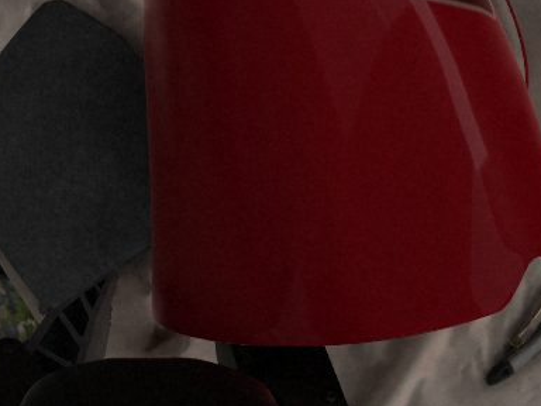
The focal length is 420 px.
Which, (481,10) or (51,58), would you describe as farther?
(51,58)

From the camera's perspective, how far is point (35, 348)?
100 millimetres

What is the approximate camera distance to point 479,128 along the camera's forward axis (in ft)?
0.304

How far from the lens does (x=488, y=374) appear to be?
24.5 cm

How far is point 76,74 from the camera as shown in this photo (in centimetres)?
24.4

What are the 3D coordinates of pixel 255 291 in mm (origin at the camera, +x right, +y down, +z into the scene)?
(-3, 20, 95)

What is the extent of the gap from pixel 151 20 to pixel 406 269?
111 mm

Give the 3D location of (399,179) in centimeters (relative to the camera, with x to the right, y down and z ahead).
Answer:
(2.8, -0.5, 8.9)

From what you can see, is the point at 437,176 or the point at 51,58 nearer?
the point at 437,176

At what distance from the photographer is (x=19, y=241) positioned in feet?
0.832

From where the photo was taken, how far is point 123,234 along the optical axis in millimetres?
247

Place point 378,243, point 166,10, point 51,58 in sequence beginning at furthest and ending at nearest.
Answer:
point 51,58 → point 166,10 → point 378,243

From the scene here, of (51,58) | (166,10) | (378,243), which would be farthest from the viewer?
(51,58)

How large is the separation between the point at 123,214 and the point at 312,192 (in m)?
0.185

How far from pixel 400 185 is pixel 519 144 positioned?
0.134 ft

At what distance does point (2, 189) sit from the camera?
0.838ft

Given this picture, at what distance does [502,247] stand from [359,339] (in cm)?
3.9

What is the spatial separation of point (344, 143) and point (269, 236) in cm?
2.6

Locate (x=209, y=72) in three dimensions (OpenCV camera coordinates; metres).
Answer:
(-0.015, -0.034, 0.105)

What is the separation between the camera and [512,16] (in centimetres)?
19.7

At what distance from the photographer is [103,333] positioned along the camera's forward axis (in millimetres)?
128

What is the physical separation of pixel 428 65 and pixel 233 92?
4.9cm

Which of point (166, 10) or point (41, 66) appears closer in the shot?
point (166, 10)
